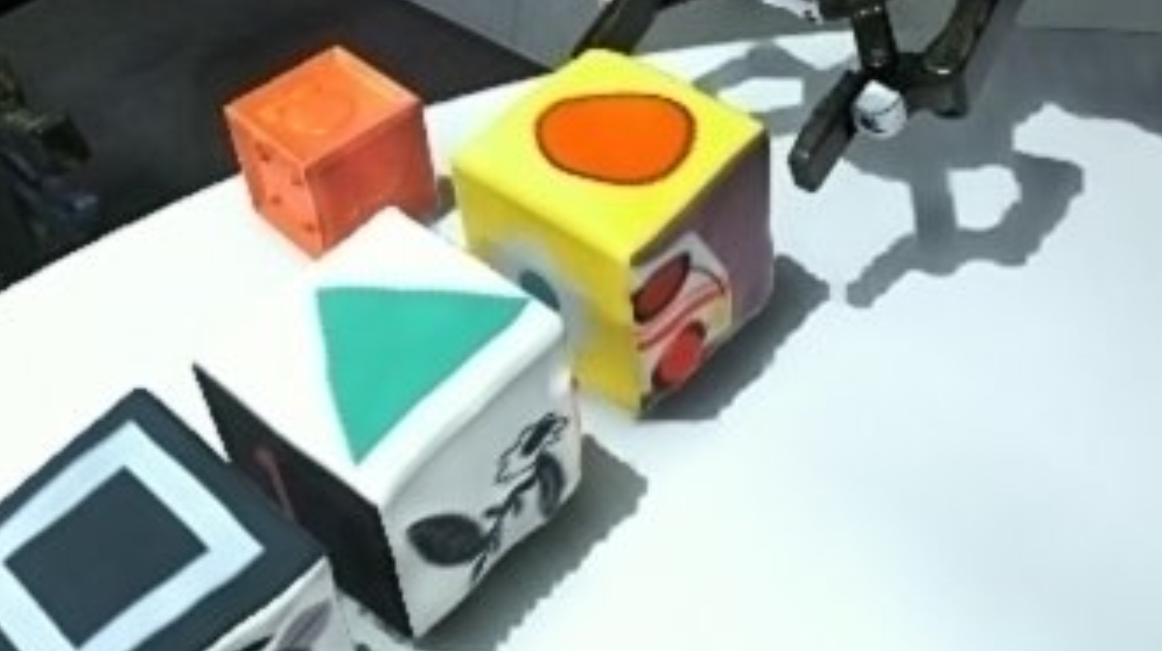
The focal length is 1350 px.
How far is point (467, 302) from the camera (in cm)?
37.4
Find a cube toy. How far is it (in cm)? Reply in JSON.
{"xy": [414, 400], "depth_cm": 34.9}
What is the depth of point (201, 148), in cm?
173.7
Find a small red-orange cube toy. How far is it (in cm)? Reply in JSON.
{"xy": [362, 155], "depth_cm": 49.0}
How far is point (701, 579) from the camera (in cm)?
39.1
